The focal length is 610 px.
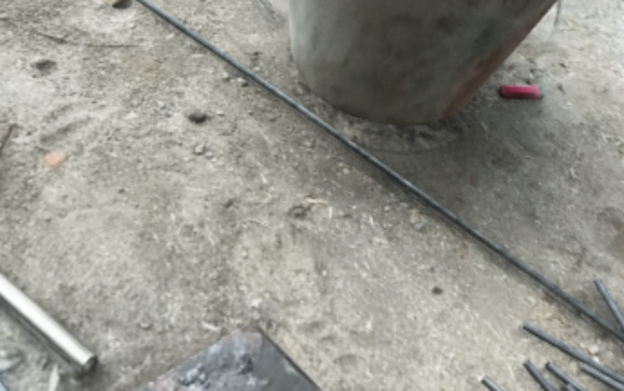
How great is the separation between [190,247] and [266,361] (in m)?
0.132

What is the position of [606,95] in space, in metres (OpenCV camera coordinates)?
(0.312, -0.106, 0.646)

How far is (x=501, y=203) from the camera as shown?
20.95 inches

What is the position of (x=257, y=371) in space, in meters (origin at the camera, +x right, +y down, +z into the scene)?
(-0.030, 0.098, 0.335)

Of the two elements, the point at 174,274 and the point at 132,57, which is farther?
the point at 132,57

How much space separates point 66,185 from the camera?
0.456 metres

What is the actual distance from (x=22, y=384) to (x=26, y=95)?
244 millimetres

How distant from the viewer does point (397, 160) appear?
1.745ft

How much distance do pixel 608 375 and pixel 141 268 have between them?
13.63 inches

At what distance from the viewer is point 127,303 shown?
1.340 ft

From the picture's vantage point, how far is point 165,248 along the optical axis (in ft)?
1.437

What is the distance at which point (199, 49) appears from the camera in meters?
0.571

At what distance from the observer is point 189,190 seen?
472 mm

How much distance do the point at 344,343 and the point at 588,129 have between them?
1.173ft

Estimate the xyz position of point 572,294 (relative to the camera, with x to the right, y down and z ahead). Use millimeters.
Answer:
(210, 80, 487)

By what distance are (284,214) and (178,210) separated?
81 millimetres

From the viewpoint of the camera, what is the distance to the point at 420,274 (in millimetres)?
468

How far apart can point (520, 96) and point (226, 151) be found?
30.2 centimetres

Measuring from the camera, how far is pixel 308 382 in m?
0.338
